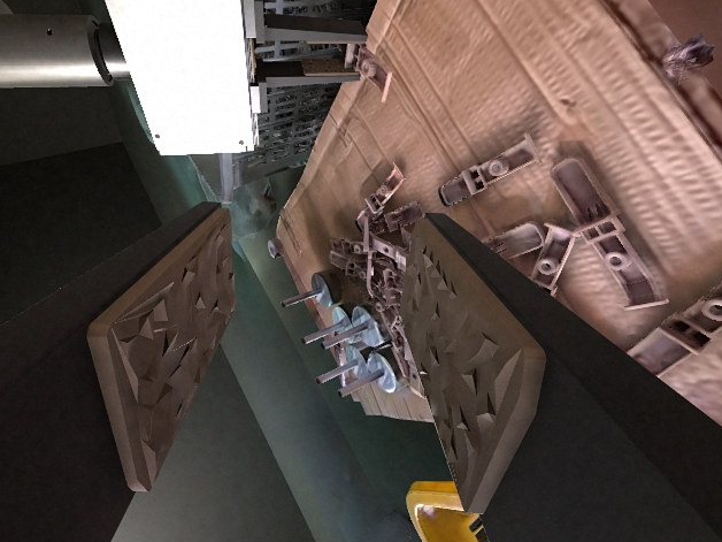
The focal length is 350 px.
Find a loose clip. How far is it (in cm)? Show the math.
Position in the image: (582, 195)
Edge pixels: (557, 163), (652, 305)
Size in the image = sqrt((652 - 557)^2 + (305 - 163)^2) = 171 px
True size ≈ 10.1 cm
Depth = focal length * true size / size in the image = 350 * 10.1 / 171 = 20.7 cm
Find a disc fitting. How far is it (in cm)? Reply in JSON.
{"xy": [390, 380], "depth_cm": 46.0}
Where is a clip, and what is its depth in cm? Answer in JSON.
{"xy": [507, 159], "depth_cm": 25.0}
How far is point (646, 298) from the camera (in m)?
0.205
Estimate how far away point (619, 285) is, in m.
0.224
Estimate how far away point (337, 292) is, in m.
0.546
